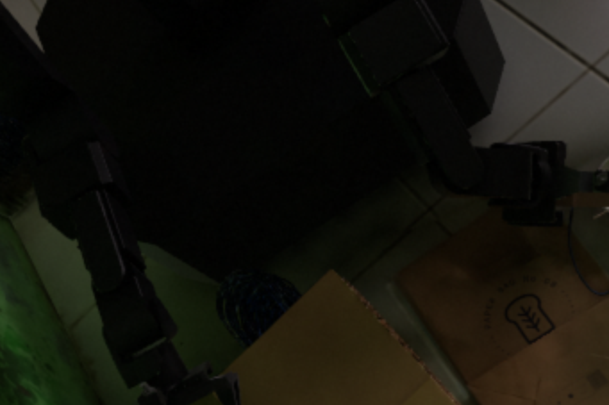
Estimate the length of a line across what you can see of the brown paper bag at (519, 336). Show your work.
True size ≈ 20.4 cm
Edge pixels: (461, 377), (589, 289)
Size in the image = √((589 - 461)² + (377 - 289)²) = 155 px
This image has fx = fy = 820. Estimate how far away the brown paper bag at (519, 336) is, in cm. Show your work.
Depth = focal length × true size / size in the image = 820 × 20.4 / 155 = 107.9 cm
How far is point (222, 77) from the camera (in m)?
1.196
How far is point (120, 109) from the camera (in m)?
1.276
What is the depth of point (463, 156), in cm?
94.0
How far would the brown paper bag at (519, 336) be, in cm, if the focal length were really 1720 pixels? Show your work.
Depth = focal length × true size / size in the image = 1720 × 20.4 / 155 = 226.4 cm
